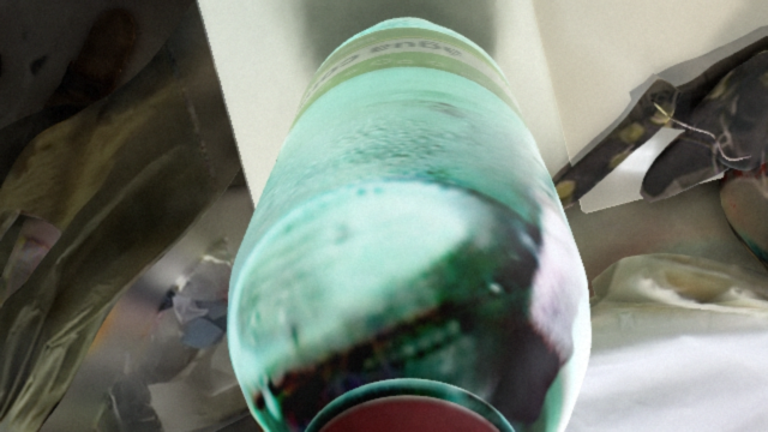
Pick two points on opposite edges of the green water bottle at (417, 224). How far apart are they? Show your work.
Actual size: about 5.6 cm
Edges: (249, 224), (568, 224)
Size in the image = 568 - 249 = 319 px
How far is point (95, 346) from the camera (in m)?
0.760
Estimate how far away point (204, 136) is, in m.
0.593
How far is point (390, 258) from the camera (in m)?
0.127
